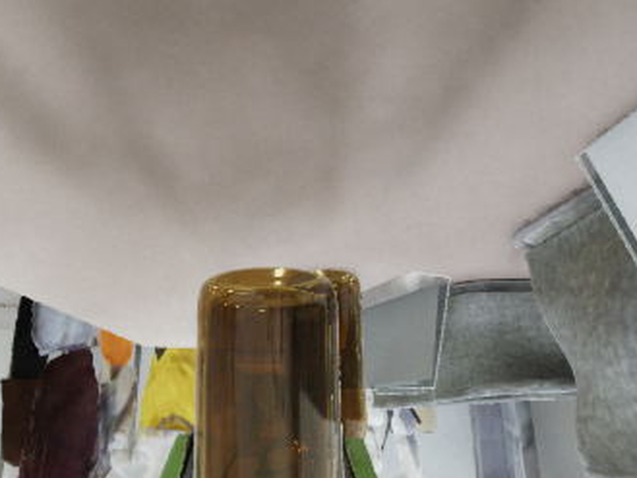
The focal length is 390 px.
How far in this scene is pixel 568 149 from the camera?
0.524ft

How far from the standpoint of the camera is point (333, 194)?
0.17m

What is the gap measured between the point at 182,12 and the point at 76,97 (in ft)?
0.15

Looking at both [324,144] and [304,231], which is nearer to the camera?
[324,144]

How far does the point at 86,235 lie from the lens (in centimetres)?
19.5

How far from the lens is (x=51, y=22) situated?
0.09 metres

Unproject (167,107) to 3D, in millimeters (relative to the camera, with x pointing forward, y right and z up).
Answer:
(120, -48, 38)

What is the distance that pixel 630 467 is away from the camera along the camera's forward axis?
156mm

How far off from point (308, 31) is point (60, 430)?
72.01 inches

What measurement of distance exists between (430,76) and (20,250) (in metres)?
0.23

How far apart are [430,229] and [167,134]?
13.8cm

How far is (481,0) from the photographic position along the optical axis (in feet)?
0.34

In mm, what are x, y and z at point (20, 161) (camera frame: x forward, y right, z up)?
(135, -114, 28)

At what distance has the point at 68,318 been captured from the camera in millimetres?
1554

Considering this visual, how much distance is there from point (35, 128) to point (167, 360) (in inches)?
68.82

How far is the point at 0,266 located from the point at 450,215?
0.28 m

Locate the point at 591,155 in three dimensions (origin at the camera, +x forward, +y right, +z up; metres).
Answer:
(0.156, 0.086, 0.023)

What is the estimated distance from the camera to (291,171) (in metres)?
0.16

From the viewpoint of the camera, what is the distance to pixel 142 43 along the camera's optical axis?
10.0 centimetres
